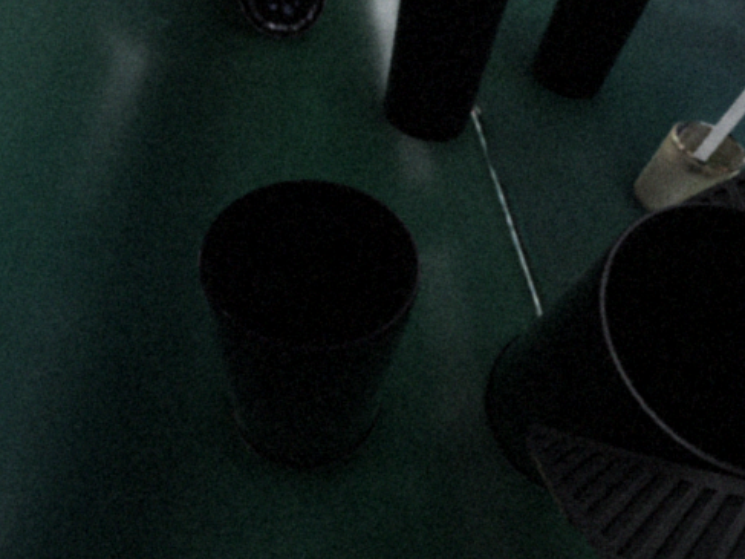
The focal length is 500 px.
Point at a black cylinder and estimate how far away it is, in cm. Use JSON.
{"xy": [288, 250], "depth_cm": 17.9}
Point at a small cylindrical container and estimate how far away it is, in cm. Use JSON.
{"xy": [686, 153], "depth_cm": 29.4}
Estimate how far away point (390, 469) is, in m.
0.206
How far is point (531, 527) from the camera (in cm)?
20.2
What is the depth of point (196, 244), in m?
0.256
